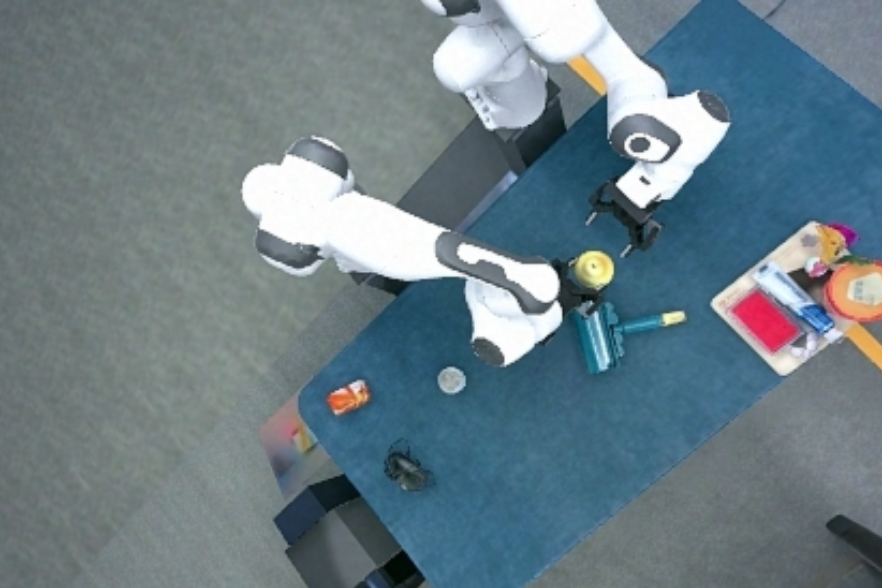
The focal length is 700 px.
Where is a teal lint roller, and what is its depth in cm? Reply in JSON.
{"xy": [591, 331], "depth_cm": 154.3}
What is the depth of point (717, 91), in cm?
152.9
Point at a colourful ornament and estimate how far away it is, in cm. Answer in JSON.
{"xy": [846, 237], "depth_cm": 131.7}
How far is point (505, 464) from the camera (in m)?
1.646
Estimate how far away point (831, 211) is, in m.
1.445
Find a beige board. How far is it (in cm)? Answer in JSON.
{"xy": [807, 346], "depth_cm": 144.1}
